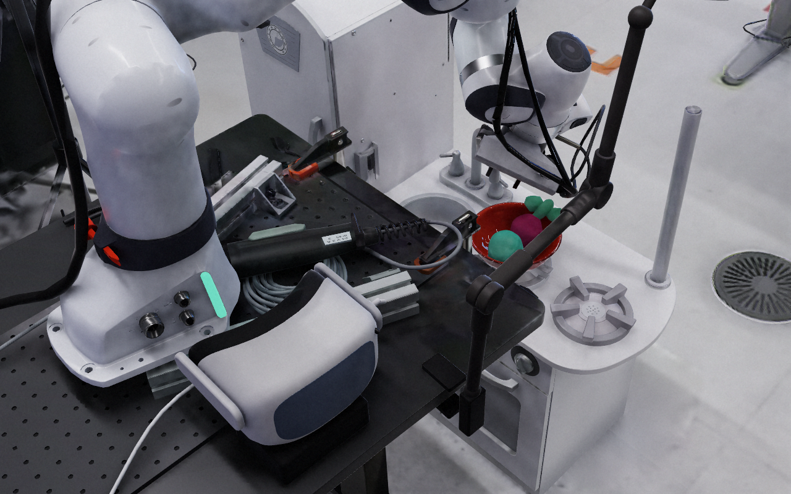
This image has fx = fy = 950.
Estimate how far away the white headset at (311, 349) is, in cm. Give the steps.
True span ≈ 19.8 cm
Edge pixels: (217, 410), (376, 308)
Span in the image = √((376 − 217)² + (410 − 308)²) = 189 px
Distance from the camera = focal length × true span / span in the image = 950 × 19.8 / 189 = 99.5 cm
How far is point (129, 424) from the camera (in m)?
1.056
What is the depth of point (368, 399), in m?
1.077
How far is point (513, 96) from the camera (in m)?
1.298
